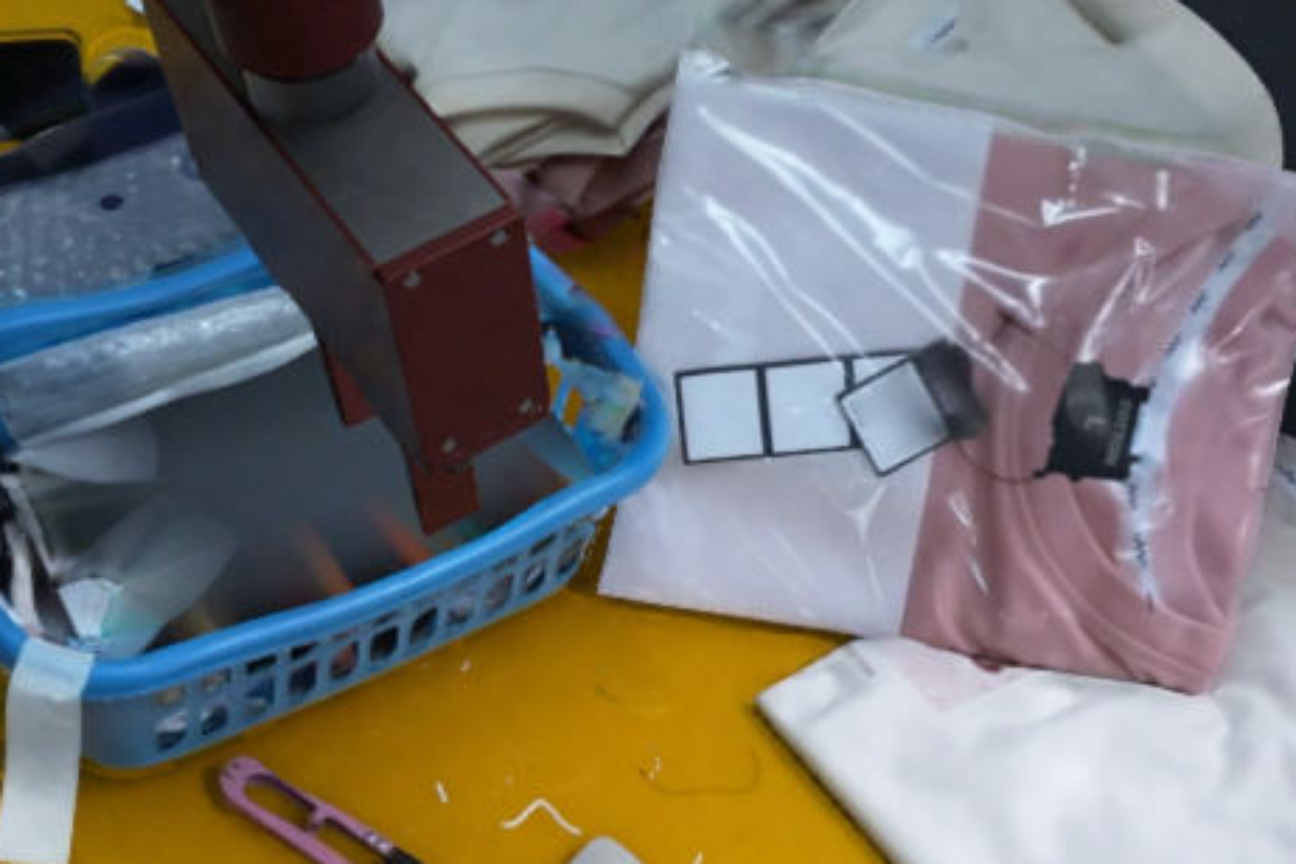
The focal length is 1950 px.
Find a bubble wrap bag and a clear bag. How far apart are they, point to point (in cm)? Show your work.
Bubble wrap bag: at (37, 399), depth ≈ 76.6 cm
Clear bag: at (1036, 338), depth ≈ 82.5 cm
Difference across the image ≈ 40.4 cm
Depth difference = 82.5 − 76.6 = 5.9 cm
Distance = √(difference across the image² + depth difference²) = √(40.4² + 5.9²) = 40.8 cm
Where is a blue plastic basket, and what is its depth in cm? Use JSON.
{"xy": [624, 436], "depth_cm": 82.8}
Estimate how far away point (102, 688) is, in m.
0.689
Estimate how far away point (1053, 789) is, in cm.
82.0
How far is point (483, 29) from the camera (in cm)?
97.5
